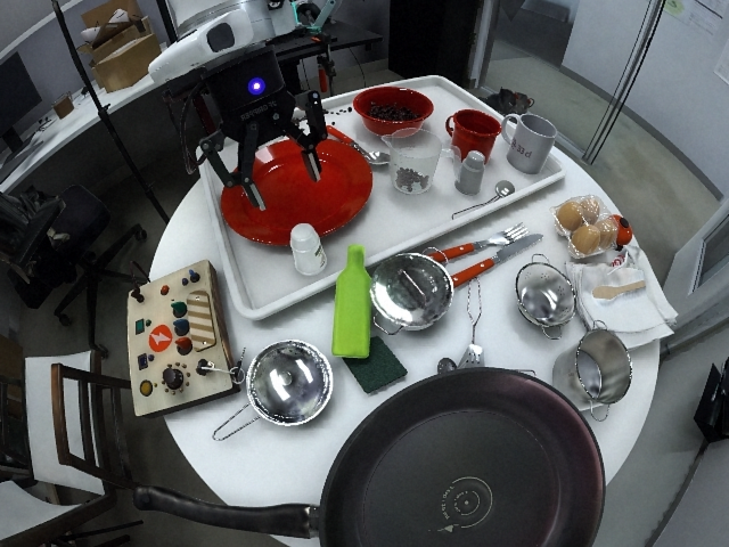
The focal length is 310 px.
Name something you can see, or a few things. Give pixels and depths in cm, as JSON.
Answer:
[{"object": "wooden toy board", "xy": [163, 361], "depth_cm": 33.6}, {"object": "small shaker bottle", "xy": [314, 256], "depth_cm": 40.1}, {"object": "red handled knife", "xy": [476, 268], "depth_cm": 42.2}, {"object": "dark frying pan", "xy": [383, 490], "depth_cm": 28.5}, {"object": "office chair", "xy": [78, 215], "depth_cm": 87.7}, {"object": "clear plastic cup", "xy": [409, 144], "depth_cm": 49.3}]

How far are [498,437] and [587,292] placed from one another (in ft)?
0.81

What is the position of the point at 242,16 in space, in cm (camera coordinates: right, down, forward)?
(-10.2, -21.3, 18.6)

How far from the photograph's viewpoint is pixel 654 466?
499 millimetres

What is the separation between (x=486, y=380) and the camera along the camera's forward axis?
31.5 centimetres

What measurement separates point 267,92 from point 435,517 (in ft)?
1.52

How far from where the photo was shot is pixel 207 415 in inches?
13.01

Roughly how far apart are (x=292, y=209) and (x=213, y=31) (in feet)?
1.08

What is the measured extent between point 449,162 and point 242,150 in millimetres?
390

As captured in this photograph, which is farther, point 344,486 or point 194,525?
point 194,525

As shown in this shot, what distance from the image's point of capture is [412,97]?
60.6cm

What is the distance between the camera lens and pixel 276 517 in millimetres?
223

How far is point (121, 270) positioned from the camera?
4.304 feet

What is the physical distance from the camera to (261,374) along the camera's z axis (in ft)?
1.08

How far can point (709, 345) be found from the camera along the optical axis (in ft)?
2.10

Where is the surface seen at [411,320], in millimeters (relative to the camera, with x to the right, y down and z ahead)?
(54, 54, 351)

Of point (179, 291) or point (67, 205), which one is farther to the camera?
point (67, 205)

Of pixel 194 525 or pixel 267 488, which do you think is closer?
pixel 267 488
